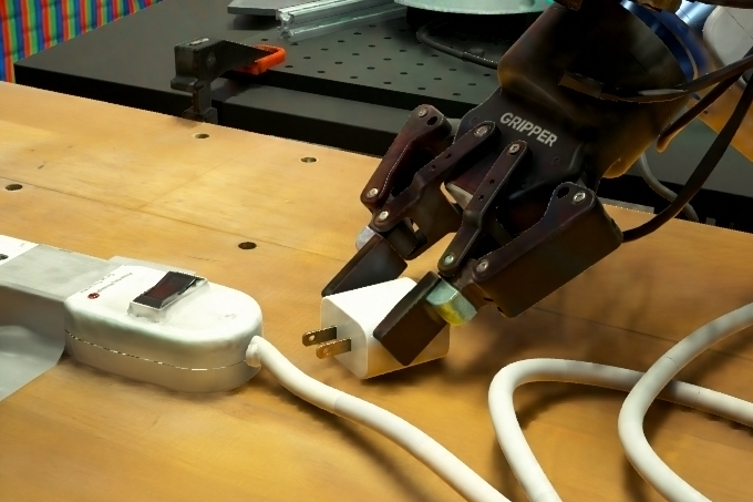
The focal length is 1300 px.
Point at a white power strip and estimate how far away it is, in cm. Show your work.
Pixel: (176, 350)
Edge pixels: (64, 303), (261, 352)
Span in pixels = √((261 - 64)² + (352 - 303)²) = 203 px
Actual span ≈ 8.8 cm
Distance from the camera = focal length · actual span / span in pixels = 1300 · 8.8 / 203 = 56.4 cm
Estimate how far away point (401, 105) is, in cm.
86.0
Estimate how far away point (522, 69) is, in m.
0.55
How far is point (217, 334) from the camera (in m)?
0.53
